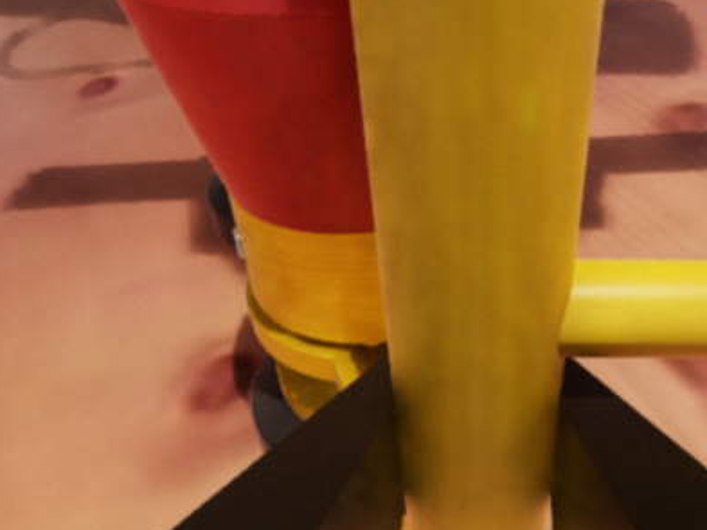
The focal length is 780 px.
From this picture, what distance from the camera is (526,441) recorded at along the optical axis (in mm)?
63

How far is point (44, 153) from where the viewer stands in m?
0.237

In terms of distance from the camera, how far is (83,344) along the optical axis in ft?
0.539

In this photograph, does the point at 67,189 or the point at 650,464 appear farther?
the point at 67,189

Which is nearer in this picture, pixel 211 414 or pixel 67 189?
pixel 211 414

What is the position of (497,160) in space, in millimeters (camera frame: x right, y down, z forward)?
(9, -6, 46)

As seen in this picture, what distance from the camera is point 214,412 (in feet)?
0.471

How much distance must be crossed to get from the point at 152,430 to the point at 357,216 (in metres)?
0.070

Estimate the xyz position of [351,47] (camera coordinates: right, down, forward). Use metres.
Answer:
(0.000, -0.020, 0.075)

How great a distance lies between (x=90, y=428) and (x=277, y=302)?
0.185 feet

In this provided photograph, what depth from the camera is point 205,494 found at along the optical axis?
0.421 ft

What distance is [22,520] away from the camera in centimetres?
12.9

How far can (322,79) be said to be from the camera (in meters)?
0.078

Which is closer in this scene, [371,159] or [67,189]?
[371,159]

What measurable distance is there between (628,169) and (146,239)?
0.396 feet

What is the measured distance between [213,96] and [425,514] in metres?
0.047

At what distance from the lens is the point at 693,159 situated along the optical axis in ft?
0.654
